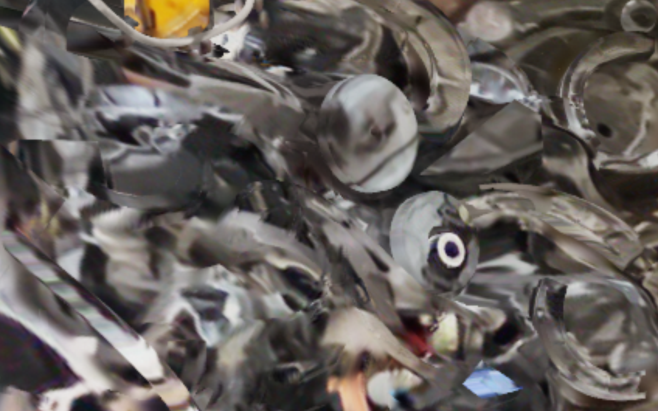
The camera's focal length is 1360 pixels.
[request] What's the z-distance of the spot at (433, 30) from the camera?
[reply] about 1051 millimetres
[request] Tell me the distance between the camera and the spot at (360, 92).
[reply] about 982 millimetres
[request] In this picture, how far from the camera is the spot at (553, 216)?
[reply] about 1002 millimetres
[request] Would the spot at (360, 160) be more than 400 millimetres from the camera in this shot?
[reply] yes
[request] Find the depth of the spot at (461, 202).
[reply] about 1014 millimetres
